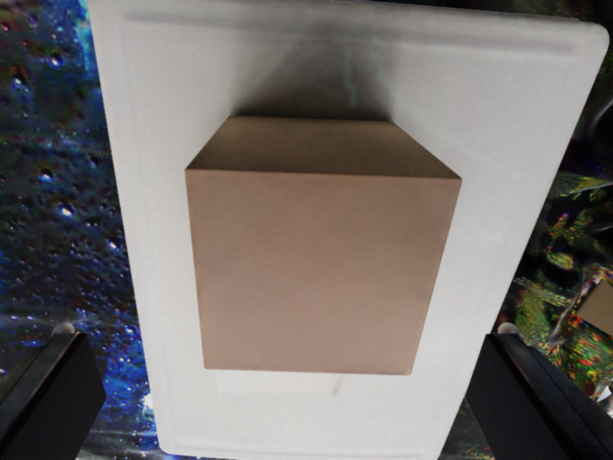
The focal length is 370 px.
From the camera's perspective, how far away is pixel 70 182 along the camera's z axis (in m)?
0.34

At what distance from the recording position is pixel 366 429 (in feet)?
0.69

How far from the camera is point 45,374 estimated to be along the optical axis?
2.50 inches

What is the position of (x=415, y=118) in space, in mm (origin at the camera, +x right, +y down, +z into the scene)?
(38, -39, 132)

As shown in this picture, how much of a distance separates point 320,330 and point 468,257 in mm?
91

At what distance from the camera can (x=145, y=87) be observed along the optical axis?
0.12 meters

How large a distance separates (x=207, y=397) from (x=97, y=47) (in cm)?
17.0

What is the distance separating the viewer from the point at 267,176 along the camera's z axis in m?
0.08

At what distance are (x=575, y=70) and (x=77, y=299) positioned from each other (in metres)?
0.46

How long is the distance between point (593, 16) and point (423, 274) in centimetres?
30.2

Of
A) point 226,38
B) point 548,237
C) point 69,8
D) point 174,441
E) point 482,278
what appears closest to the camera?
point 226,38

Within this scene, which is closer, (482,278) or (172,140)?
(172,140)

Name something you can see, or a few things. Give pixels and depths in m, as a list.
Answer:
- light brown block (282,264): 0.086 m

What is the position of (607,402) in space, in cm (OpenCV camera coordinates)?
(33.6, 19.3, 42.9)

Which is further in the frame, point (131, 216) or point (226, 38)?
point (131, 216)

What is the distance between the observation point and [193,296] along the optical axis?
16.4cm

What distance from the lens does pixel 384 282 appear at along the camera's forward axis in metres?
0.09

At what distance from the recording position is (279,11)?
11.4cm
